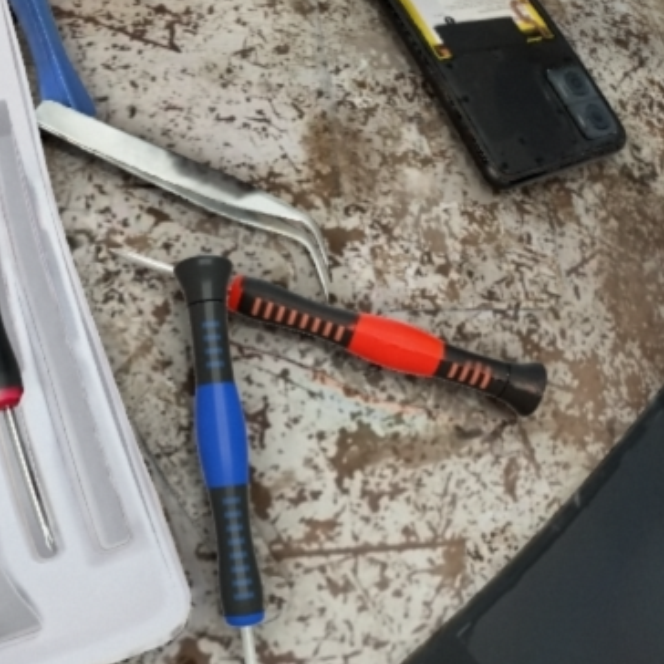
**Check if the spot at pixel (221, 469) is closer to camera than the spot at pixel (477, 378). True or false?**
True

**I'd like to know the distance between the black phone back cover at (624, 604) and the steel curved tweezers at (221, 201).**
I get 171mm.

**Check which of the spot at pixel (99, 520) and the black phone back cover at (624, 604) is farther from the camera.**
My answer is the black phone back cover at (624, 604).

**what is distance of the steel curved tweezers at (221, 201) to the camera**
It's about 184mm away.

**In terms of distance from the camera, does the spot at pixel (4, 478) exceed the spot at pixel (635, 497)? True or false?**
False

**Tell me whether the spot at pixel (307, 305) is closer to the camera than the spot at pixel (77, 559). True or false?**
False

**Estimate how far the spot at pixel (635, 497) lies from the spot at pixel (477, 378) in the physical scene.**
Just about 70mm.

